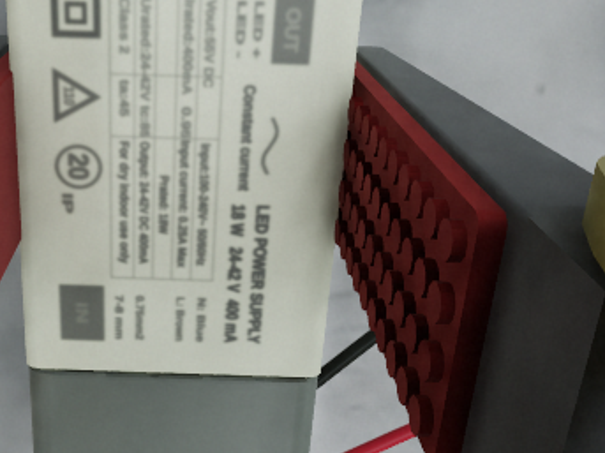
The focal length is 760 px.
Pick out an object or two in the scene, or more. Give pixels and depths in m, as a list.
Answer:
- white module [196,261]: 0.094 m

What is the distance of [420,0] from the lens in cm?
12.8

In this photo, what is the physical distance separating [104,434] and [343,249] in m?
0.043

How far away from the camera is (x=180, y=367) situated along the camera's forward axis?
0.100m

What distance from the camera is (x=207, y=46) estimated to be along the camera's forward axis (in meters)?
0.084

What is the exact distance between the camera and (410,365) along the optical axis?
6.8cm

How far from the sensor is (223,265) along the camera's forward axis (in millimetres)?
95

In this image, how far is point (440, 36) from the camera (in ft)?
0.428

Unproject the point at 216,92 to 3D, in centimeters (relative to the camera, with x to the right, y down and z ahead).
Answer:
(-1.0, -1.5, 8.6)

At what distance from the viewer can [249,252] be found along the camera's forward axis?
9.5 cm

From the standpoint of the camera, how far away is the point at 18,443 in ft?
0.500

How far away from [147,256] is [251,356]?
2.0 cm

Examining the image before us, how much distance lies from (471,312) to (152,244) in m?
0.048

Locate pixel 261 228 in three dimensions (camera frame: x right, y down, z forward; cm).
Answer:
(-0.5, 0.0, 9.4)
